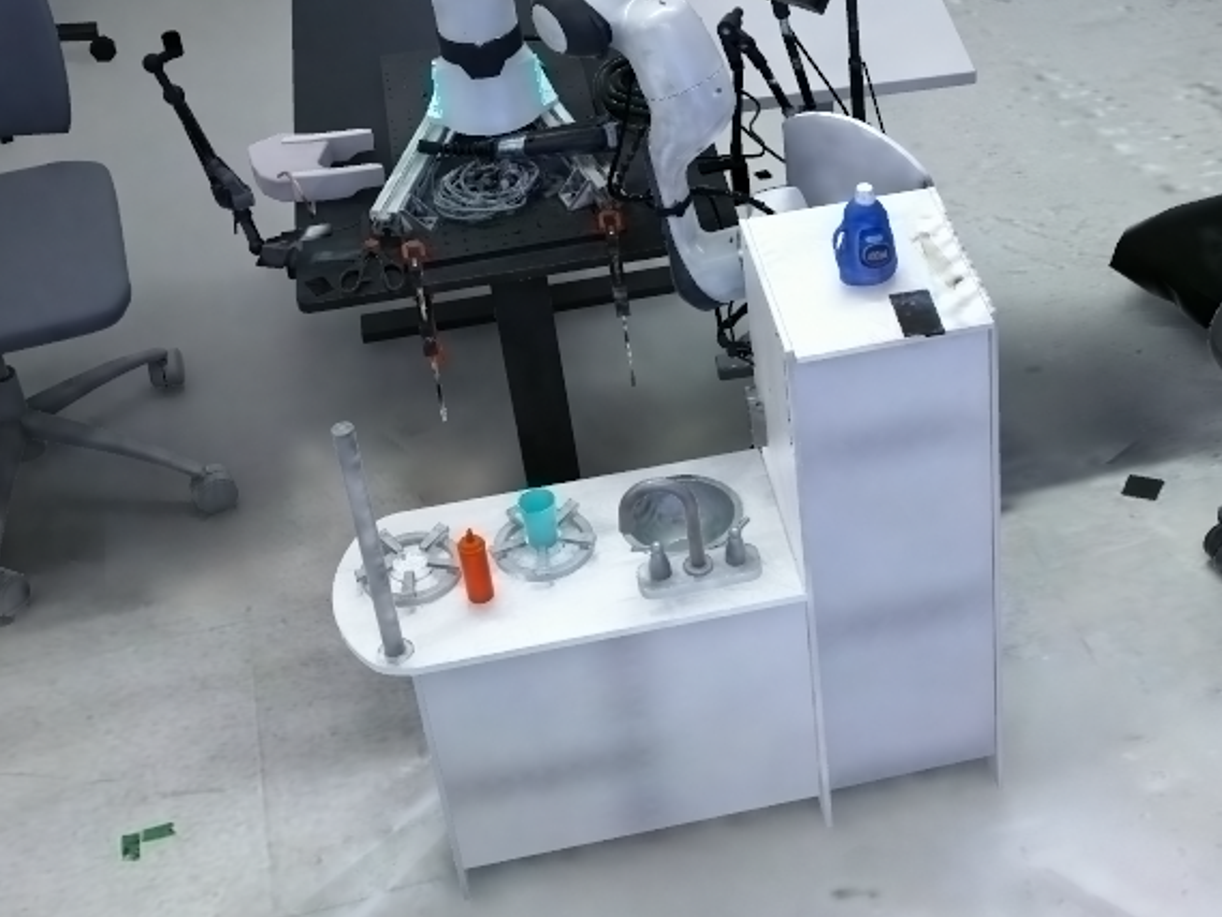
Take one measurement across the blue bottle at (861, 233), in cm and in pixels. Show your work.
Actual span ≈ 11.3 cm
Endpoints: (854, 197), (872, 285)
Span in pixels = √((872 - 854)² + (285 - 197)²) = 90 px
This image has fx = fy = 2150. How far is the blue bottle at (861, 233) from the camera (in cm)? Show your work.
Depth = focal length × actual span / span in pixels = 2150 × 11.3 / 90 = 269.9 cm
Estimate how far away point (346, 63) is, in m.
3.357
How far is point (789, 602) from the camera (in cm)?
271.7
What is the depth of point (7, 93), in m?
3.464
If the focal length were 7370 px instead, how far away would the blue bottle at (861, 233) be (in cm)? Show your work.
Depth = focal length × actual span / span in pixels = 7370 × 11.3 / 90 = 925.3 cm
